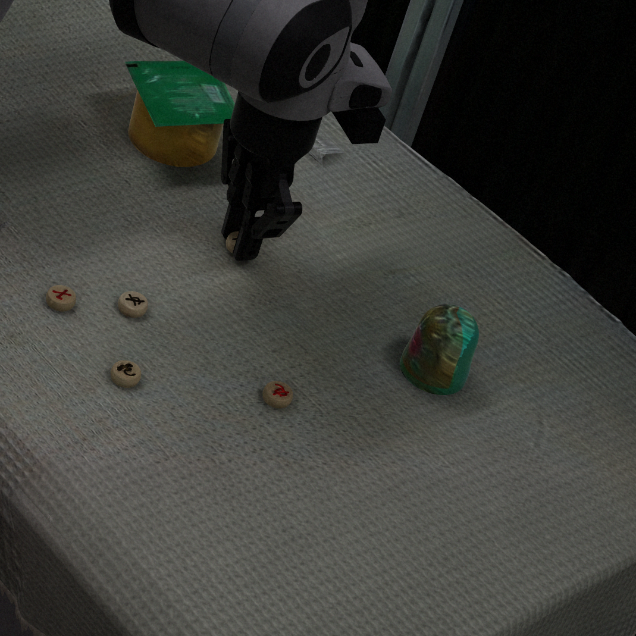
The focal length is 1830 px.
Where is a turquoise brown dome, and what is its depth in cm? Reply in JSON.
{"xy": [456, 340], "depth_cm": 155.5}
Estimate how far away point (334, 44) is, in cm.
141.8
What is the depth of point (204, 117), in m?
1.71
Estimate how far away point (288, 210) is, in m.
1.56
